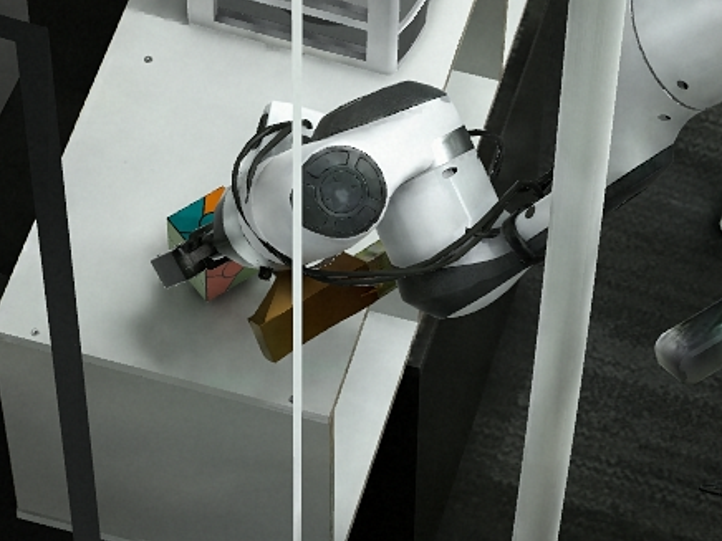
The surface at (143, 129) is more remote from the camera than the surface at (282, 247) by 0.4m.
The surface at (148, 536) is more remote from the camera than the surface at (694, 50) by 0.7m.
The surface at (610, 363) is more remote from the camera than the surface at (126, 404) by 0.9m.
